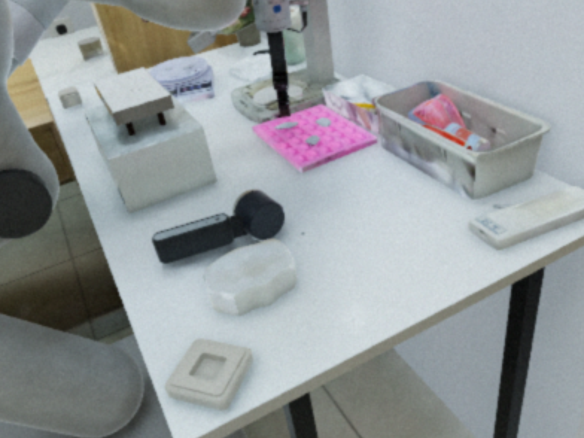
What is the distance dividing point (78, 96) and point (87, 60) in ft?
1.199

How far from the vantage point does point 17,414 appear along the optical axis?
36.31 inches

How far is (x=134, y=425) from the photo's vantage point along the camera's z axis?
110.6cm

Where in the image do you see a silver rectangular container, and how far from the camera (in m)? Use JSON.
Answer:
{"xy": [461, 169], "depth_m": 0.729}

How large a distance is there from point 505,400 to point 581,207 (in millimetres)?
460

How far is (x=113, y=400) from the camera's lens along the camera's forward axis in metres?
1.015

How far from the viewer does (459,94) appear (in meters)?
0.858

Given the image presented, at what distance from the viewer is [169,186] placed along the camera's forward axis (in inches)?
33.48

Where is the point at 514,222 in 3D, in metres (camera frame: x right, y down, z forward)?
(0.272, 0.004, 0.662)

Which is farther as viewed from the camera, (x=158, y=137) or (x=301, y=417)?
(x=158, y=137)

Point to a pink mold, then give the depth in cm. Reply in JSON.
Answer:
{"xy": [353, 136], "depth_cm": 92.8}

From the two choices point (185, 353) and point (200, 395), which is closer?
point (200, 395)

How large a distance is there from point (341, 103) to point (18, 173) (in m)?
0.553

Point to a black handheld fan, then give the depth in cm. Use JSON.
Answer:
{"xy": [246, 210], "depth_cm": 70.9}

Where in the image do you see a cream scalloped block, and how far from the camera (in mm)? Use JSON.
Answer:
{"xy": [268, 276], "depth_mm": 618}

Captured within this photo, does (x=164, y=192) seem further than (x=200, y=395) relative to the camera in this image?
Yes

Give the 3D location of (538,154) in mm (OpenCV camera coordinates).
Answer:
(341, -90, 749)

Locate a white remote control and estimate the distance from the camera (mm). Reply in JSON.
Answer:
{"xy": [517, 230], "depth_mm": 650}

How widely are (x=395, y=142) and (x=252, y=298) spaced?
1.243 feet

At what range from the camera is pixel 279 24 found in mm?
849

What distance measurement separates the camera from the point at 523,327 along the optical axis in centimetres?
85.6

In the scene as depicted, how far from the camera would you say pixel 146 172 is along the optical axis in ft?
2.698
